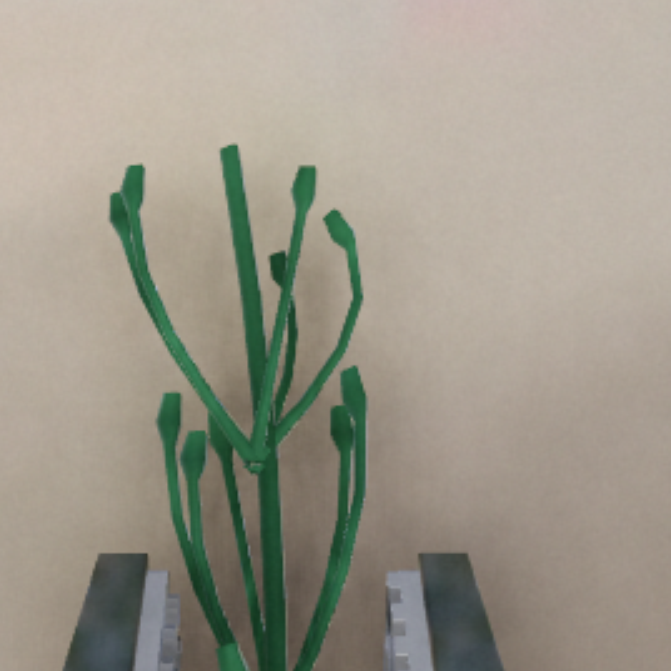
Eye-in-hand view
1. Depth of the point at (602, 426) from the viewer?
6.9 inches.
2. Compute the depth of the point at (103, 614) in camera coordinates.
5.0 inches.
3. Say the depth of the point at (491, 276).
7.1 inches.
